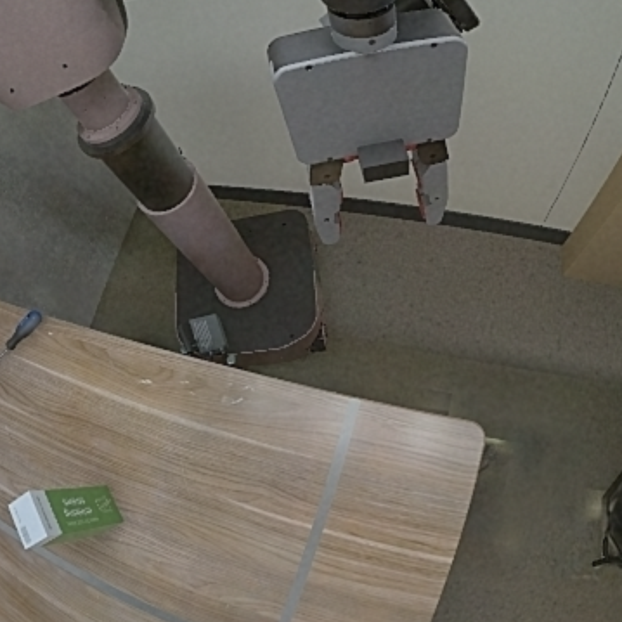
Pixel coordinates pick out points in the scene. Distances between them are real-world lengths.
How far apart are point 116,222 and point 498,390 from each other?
1713 mm

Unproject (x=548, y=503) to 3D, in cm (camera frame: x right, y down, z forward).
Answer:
(83.9, 66.1, 134.7)

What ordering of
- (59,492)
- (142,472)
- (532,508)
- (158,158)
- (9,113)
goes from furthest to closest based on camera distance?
(532,508)
(9,113)
(158,158)
(142,472)
(59,492)

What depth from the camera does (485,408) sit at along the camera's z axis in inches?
58.73

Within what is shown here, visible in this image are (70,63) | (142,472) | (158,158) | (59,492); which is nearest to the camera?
(70,63)

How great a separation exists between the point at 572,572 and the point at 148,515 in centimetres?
144.5

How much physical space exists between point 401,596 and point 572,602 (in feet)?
3.811

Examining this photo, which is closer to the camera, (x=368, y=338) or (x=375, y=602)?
(x=375, y=602)

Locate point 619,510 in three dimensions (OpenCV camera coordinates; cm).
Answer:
(108.1, 68.0, 122.6)

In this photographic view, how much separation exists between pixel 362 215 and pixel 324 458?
1.272m

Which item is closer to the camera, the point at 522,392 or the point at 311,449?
the point at 311,449

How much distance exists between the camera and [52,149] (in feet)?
4.645

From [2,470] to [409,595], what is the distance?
0.825m

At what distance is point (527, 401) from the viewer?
147.2 cm

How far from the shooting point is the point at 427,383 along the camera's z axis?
1553mm

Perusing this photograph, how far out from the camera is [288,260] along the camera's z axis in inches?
59.53

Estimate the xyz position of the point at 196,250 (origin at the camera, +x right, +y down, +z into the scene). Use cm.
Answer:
(-28.5, -15.2, 110.6)

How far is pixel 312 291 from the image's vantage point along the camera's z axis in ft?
4.801

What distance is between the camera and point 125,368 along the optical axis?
0.797m

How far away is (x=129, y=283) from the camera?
1.875 metres

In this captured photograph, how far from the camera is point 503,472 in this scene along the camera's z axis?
1412mm

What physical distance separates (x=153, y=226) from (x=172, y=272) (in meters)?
0.276

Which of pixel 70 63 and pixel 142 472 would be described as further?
pixel 142 472
